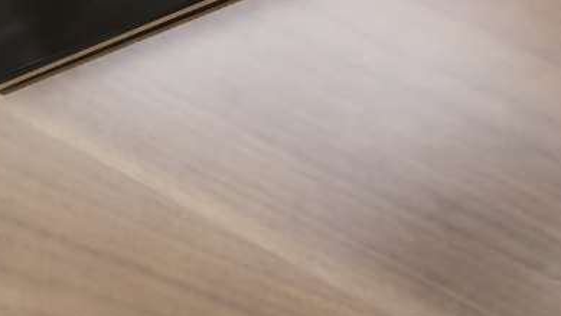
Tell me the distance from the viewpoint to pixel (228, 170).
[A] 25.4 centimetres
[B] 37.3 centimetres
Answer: B
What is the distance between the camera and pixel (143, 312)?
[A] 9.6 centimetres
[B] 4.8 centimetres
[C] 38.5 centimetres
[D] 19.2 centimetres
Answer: C
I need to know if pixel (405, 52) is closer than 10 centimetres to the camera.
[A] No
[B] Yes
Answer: A
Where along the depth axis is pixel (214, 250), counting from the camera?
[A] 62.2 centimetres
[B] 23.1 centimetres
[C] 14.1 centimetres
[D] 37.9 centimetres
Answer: D
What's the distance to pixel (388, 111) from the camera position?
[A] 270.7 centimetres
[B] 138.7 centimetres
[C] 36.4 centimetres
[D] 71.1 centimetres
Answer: C
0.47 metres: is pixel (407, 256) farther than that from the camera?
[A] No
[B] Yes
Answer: A
